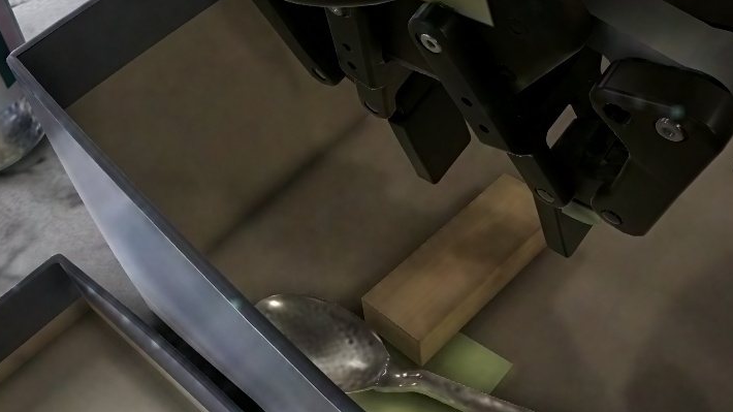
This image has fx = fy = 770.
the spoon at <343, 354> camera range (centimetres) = 25.3
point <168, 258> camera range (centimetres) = 16.9
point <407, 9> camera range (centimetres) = 16.2
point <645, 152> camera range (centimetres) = 14.4
